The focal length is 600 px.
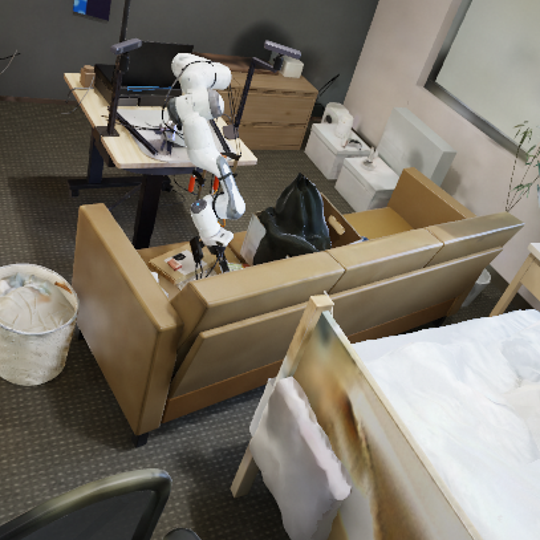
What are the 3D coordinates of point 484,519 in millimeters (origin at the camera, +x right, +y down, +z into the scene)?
(591, 684, 1646)

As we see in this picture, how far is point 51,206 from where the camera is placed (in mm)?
3354

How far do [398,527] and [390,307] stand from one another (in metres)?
1.346

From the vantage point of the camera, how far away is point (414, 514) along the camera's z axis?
1.431m

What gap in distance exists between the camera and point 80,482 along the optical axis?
2.201 meters

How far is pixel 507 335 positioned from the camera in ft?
7.744

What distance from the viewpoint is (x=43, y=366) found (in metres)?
2.390

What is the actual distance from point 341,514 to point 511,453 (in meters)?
0.611

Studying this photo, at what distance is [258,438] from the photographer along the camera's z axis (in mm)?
1953

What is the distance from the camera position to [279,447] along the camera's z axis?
1.830 metres

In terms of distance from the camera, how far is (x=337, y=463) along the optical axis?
5.380ft

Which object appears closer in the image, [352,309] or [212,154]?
[212,154]

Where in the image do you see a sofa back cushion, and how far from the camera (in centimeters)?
[404, 255], 236.2 centimeters

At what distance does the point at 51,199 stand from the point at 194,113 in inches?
58.82

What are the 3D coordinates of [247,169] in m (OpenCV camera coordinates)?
(-0.160, -0.723, 4.261)

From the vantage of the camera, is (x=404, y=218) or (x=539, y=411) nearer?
(x=539, y=411)

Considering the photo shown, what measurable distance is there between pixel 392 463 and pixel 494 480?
0.418 m

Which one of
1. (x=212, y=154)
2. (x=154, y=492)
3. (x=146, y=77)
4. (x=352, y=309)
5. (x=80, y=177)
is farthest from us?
(x=80, y=177)

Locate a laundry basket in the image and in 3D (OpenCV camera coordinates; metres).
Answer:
(11, 301), at (-0.994, 0.121, 2.357)
